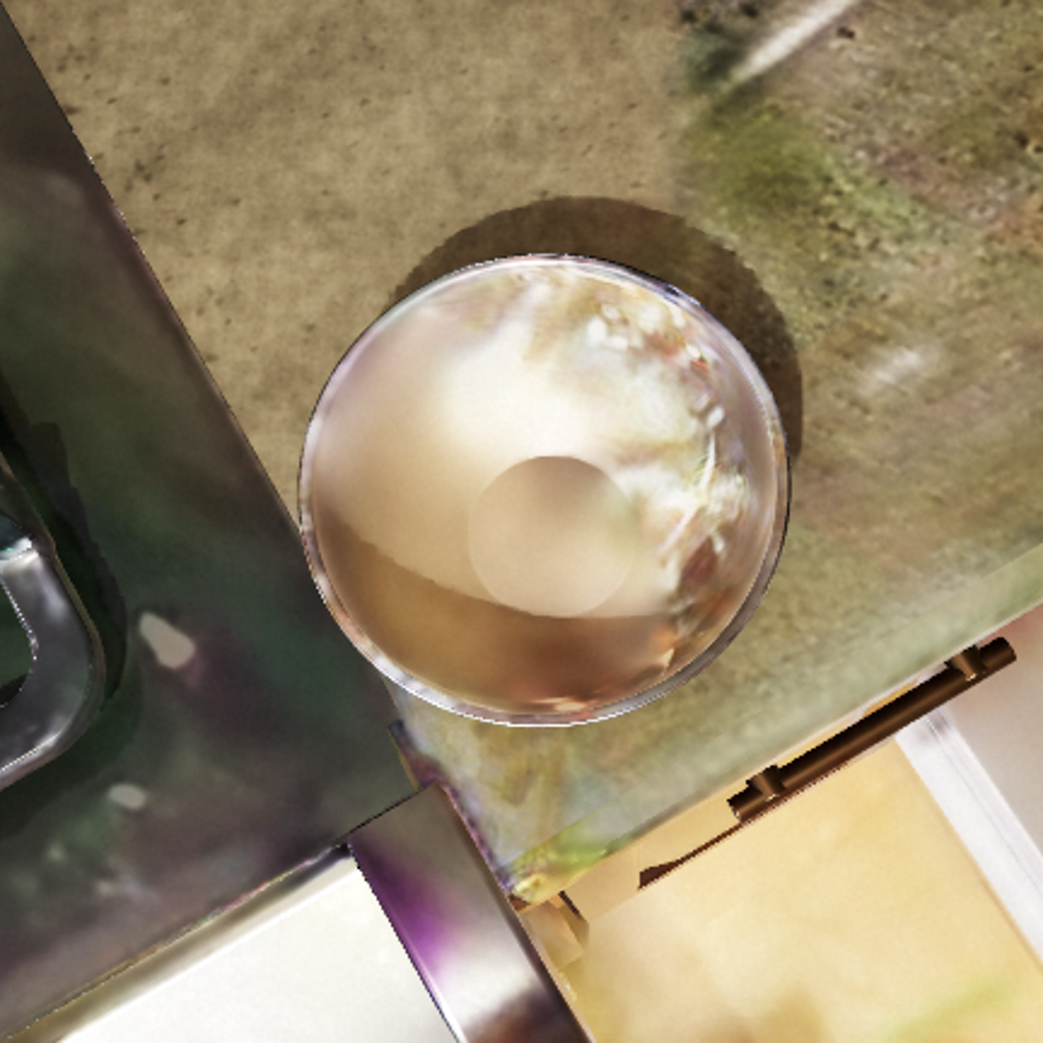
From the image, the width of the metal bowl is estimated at 12.6 cm.
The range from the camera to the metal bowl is 53.2 cm.
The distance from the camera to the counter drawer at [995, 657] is 63.4 cm.
